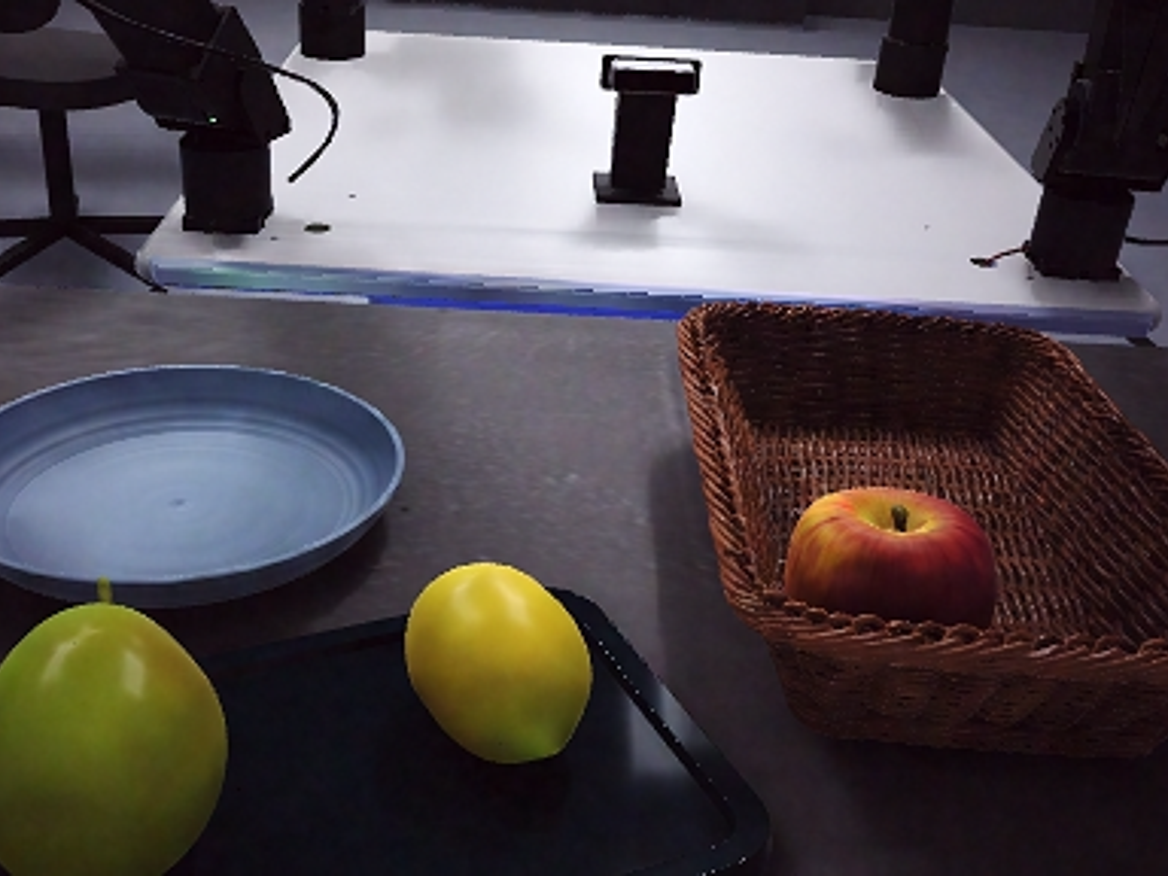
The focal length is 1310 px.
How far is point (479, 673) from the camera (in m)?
0.415
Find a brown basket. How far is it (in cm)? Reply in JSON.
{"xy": [974, 399], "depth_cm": 66.9}
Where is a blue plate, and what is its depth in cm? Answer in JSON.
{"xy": [28, 509], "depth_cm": 57.1}
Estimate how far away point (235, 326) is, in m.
0.775
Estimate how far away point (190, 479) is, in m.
0.603
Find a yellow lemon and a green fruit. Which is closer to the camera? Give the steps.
Yellow lemon: pixel (476, 628), depth ≈ 42.1 cm
Green fruit: pixel (107, 722), depth ≈ 35.3 cm
Comparison: 35.3 < 42.1
Answer: green fruit
